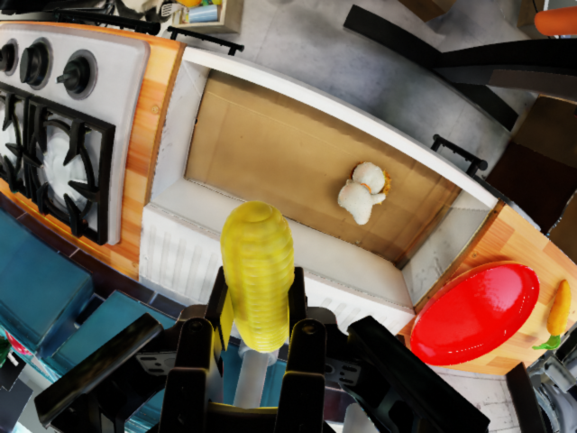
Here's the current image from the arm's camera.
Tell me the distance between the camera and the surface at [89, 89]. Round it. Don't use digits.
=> Eighteen centimetres
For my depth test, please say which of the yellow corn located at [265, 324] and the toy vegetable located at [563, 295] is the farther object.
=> The toy vegetable
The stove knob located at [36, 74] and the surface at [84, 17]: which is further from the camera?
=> The surface at [84, 17]
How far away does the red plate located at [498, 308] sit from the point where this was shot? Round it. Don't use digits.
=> Twenty-six centimetres
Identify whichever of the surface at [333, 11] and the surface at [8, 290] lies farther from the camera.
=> The surface at [333, 11]
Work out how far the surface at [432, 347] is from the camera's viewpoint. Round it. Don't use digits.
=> Thirty centimetres
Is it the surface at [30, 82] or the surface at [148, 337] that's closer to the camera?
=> The surface at [148, 337]
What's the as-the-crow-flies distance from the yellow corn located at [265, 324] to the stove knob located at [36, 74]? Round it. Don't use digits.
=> Thirty-one centimetres
